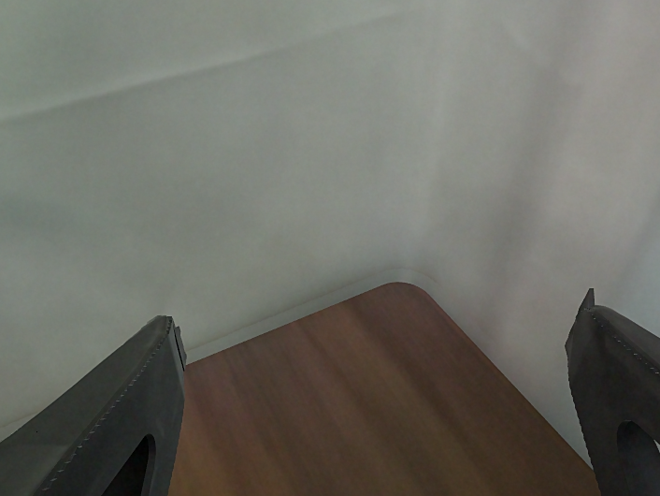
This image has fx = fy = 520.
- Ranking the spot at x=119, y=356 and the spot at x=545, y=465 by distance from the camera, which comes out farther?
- the spot at x=545, y=465
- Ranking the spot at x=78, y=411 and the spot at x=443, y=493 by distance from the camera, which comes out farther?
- the spot at x=443, y=493
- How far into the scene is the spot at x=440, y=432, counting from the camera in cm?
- around 27.6 cm
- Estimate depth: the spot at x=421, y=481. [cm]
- around 25.8 cm
